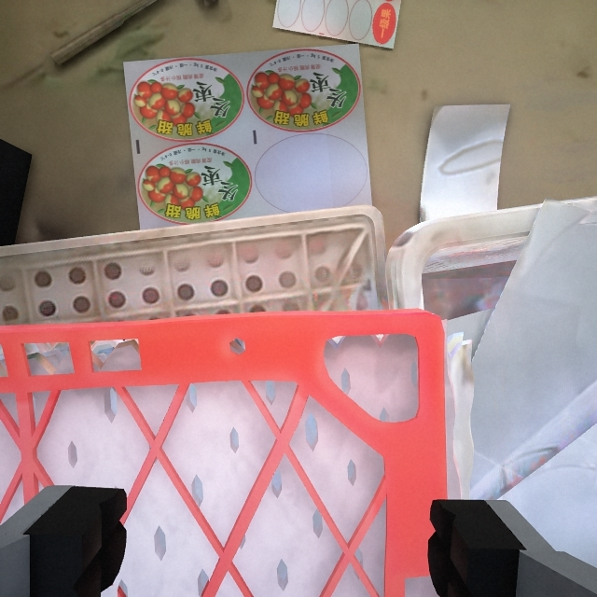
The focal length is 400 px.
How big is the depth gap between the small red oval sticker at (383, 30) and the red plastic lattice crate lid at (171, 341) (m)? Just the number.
0.441
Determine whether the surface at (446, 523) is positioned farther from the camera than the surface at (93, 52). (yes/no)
no
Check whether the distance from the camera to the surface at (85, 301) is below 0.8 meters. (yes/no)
yes
